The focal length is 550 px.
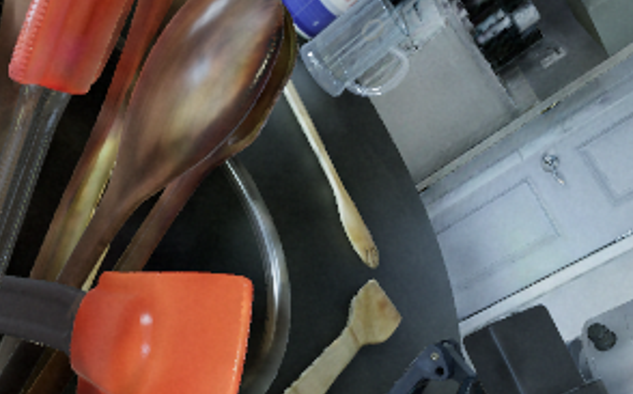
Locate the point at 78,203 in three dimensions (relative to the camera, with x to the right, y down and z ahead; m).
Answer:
(-0.078, 0.004, 0.190)

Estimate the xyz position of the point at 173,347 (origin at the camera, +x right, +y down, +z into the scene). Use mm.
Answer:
(-26, 28, 99)

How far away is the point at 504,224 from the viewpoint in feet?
7.02

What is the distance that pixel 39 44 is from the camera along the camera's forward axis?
0.14 m

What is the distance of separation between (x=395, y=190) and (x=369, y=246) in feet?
0.86

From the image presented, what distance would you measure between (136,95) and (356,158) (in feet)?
2.26

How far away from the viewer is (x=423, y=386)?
0.34m

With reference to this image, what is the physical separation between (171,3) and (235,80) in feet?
0.13

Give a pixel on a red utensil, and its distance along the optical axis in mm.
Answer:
(153, 377), 102 mm

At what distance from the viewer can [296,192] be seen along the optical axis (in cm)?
61.9

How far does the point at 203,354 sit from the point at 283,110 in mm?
644

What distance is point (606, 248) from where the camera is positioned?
190.0 cm

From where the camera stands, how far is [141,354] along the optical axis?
105 mm

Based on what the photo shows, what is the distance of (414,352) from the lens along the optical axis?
2.056 feet

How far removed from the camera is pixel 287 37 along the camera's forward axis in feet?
0.67

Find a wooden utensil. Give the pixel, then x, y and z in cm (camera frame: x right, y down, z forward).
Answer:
(362, 315), at (5.0, 12.6, 55.7)

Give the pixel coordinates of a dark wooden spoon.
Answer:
(227, 82)
